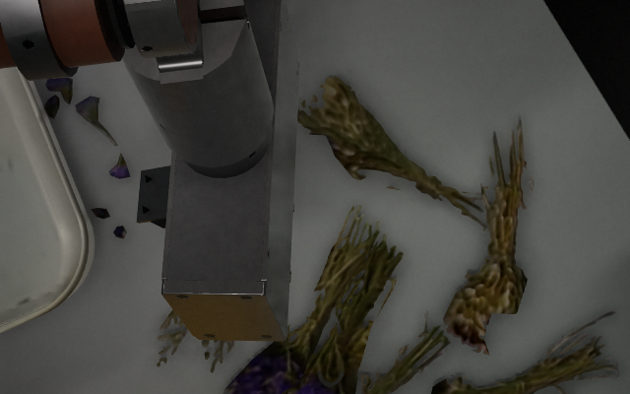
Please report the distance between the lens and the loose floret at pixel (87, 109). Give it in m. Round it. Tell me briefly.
Roughly 0.89 metres.

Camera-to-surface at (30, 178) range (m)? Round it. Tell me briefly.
It's roughly 0.89 metres from the lens.

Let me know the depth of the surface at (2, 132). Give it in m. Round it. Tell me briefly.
0.89 metres from the camera.

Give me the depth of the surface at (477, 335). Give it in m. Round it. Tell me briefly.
I'd estimate 0.84 metres.

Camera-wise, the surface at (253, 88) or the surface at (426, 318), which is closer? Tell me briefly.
The surface at (253, 88) sits closer.

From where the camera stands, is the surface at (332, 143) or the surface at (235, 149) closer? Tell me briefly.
The nearer one is the surface at (235, 149).

